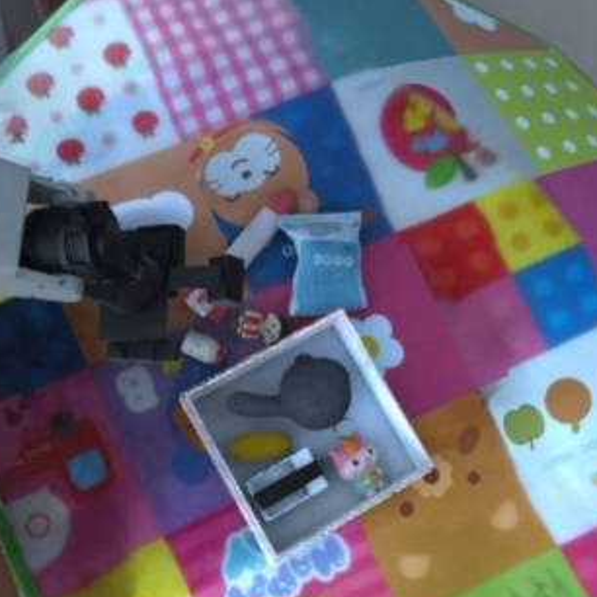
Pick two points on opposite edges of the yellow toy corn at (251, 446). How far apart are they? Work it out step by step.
Real size: about 6.8 cm
Edge pixels: (229, 450), (292, 441)
Size in pixels = sqrt((292 - 229)^2 + (450 - 441)^2) = 64 px
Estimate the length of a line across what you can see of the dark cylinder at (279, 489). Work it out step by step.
Real size: about 7.6 cm
Edge pixels: (257, 503), (319, 465)
Size in pixels = sqrt((319 - 257)^2 + (503 - 465)^2) = 73 px
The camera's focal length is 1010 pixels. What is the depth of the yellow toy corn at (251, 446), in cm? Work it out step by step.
Distance from the camera = focal length * real size / size in pixels = 1010 * 6.8 / 64 = 107.3 cm
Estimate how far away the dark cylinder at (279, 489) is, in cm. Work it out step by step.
Distance from the camera = focal length * real size / size in pixels = 1010 * 7.6 / 73 = 105.2 cm
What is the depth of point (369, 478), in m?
1.08
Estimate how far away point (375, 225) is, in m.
1.18
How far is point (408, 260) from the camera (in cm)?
117.2
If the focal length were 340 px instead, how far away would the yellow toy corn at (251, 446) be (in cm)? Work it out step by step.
Distance from the camera = focal length * real size / size in pixels = 340 * 6.8 / 64 = 36.1 cm
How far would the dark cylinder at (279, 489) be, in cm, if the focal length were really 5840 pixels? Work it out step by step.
Distance from the camera = focal length * real size / size in pixels = 5840 * 7.6 / 73 = 608.0 cm
